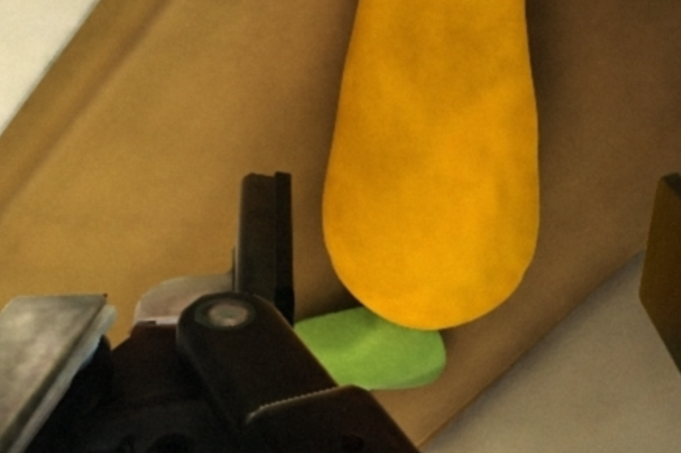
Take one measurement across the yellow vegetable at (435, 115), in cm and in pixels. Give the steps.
Real size ≈ 3.6 cm
Opposite edges: (340, 97), (537, 135)
Apparent size = √((537 - 340)² + (135 - 97)²) = 201 px
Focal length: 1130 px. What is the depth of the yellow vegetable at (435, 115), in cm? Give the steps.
Depth = focal length × real size / apparent size = 1130 × 3.6 / 201 = 20.2 cm
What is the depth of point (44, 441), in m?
0.11
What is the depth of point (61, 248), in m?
0.24
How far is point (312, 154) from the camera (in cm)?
23.2
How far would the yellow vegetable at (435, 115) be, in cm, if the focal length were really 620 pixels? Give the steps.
Depth = focal length × real size / apparent size = 620 × 3.6 / 201 = 11.1 cm
